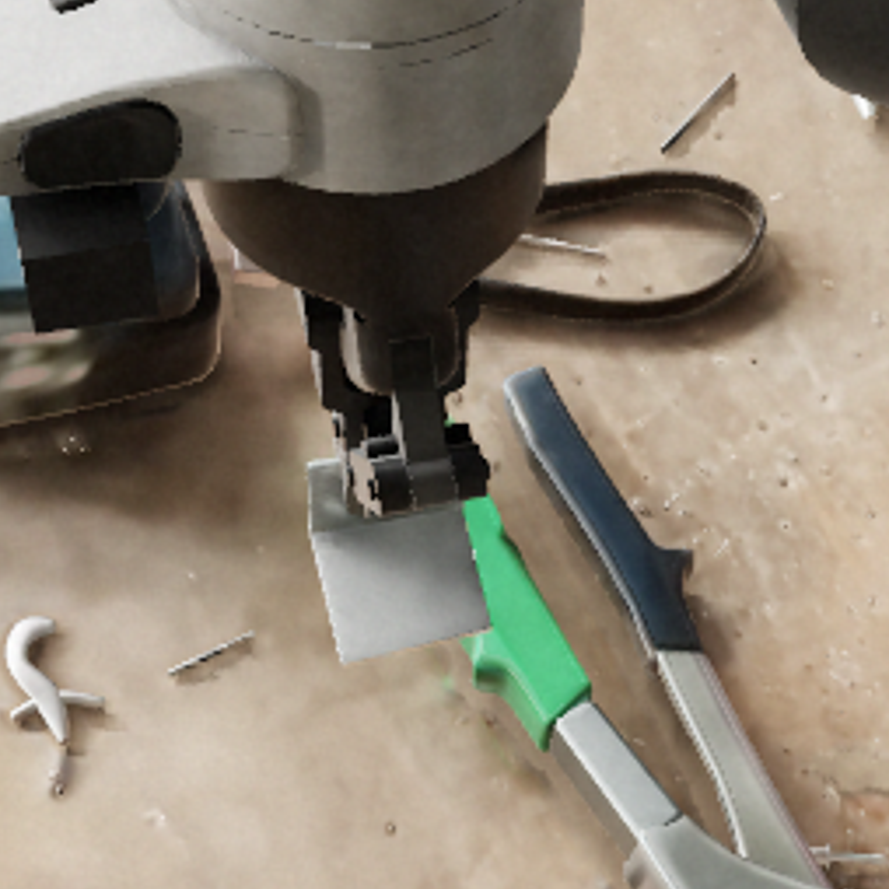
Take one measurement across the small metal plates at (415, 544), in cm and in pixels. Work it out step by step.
Actual size ≈ 3.9 cm
Edge pixels: (319, 567), (468, 533)
Apparent size = √((468 − 319)² + (567 − 533)²) = 153 px
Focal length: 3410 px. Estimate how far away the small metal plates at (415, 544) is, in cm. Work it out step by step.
Depth = focal length × actual size ÷ apparent size = 3410 × 3.9 ÷ 153 = 86.9 cm
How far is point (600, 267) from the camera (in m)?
1.044
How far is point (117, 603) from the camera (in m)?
0.966
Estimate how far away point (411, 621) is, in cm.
85.2
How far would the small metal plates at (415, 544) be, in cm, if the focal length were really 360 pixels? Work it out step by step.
Depth = focal length × actual size ÷ apparent size = 360 × 3.9 ÷ 153 = 9.2 cm
